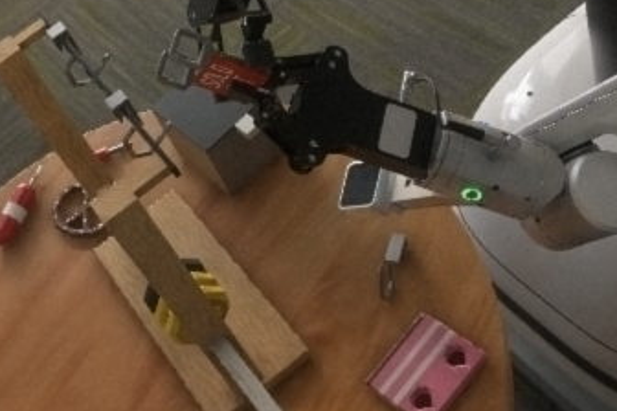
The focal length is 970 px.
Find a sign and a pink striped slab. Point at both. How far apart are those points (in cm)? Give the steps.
Sign: at (215, 77), depth ~ 67.1 cm
Pink striped slab: at (403, 367), depth ~ 75.2 cm
Gap in the image plane ~ 26.8 cm
Depth gap = 75.2 - 67.1 = 8.1 cm
Straight-line distance = sqrt(gap in the image plane**2 + depth gap**2) = sqrt(26.8**2 + 8.1**2) = 28.0 cm
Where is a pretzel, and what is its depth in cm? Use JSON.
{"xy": [81, 232], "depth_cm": 95.6}
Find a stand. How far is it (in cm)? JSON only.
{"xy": [272, 344], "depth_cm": 80.0}
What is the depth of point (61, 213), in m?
0.991
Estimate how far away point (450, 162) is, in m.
0.661
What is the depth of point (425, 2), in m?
2.057
